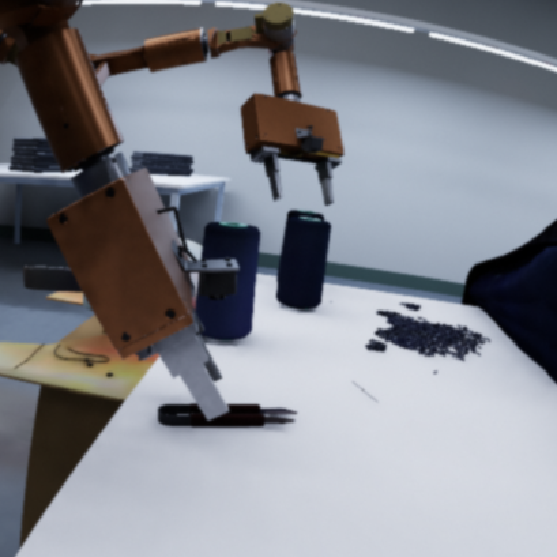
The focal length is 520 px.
**Check whether the distance from the camera to point (480, 462) is below 30 in.
1) No 2) Yes**
2)

**Estimate the camera's range to the small dark tweezers seen at (187, 418).
1) 21.2 in 2) 13.7 in**
2)

**Measure the dark navy thread cone seen at (301, 270) to point (29, 429), straight line.
1) 51.6 in 2) 99.2 in**
1)

**Of the two, point (29, 429) and the dark navy thread cone seen at (301, 270), which one is farther back?
1) the dark navy thread cone seen at (301, 270) 2) point (29, 429)**
2)

**Guess how far point (251, 507) is from the lens.
1) 19.3 in 2) 5.9 in 3) 10.7 in**
3)

